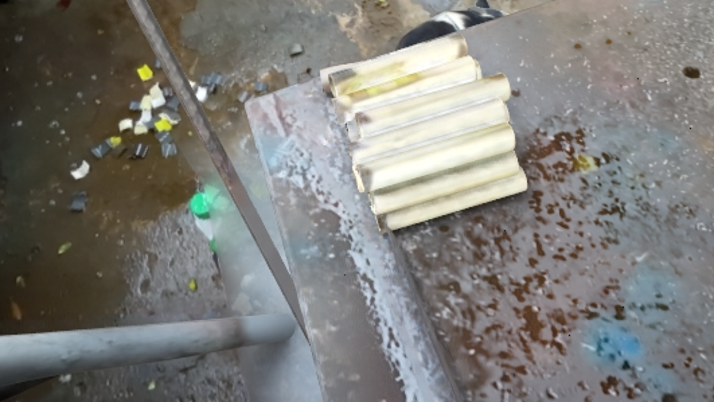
3D distance between the long metal bar at (172, 63) and point (178, 305) (cm) = 72
the long metal bar at (172, 63) observed depth (cm) = 68
point (332, 205) camera range (cm) = 46
point (178, 305) vs point (581, 174) farther = point (178, 305)
larger camera distance point (519, 140) or point (153, 183) = point (153, 183)
d(point (117, 61), point (153, 183)) (cm) = 46
real distance point (581, 174) to point (252, 179) (cm) = 102
point (117, 61) distance from viewpoint (cm) = 156
